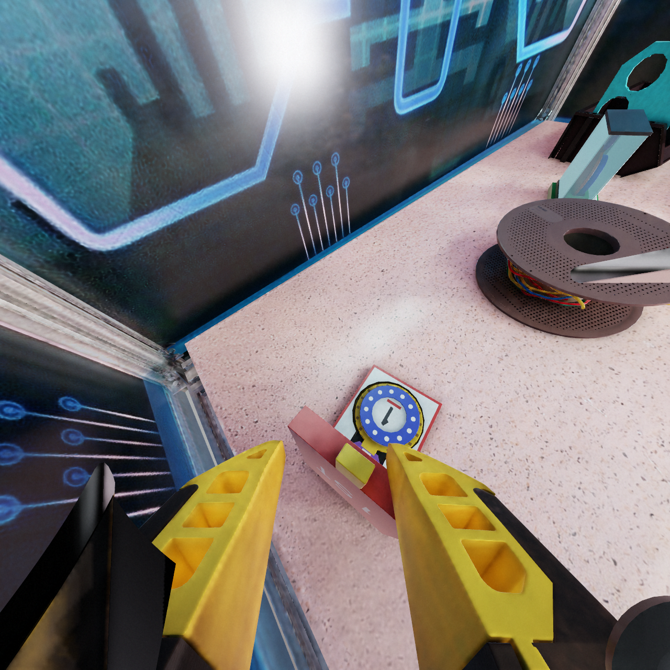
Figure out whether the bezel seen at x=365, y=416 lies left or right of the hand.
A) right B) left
A) right
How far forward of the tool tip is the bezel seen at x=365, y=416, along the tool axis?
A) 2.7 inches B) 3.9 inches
B) 3.9 inches
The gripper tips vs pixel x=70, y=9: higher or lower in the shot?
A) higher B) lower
B) lower
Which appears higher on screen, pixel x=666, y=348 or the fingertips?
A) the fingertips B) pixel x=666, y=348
B) pixel x=666, y=348
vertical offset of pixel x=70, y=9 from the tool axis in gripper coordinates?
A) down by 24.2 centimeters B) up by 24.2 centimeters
B) up by 24.2 centimeters
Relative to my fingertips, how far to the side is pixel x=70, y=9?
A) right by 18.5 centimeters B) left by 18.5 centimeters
B) left by 18.5 centimeters
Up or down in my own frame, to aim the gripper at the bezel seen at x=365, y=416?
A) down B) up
A) down
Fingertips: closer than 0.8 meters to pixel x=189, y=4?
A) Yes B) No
A) Yes
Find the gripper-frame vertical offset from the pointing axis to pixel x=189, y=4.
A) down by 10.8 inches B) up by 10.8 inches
B) up by 10.8 inches
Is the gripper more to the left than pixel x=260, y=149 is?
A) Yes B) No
B) No
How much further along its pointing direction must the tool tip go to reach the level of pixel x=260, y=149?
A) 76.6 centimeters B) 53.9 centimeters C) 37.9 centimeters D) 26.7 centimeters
D) 26.7 centimeters
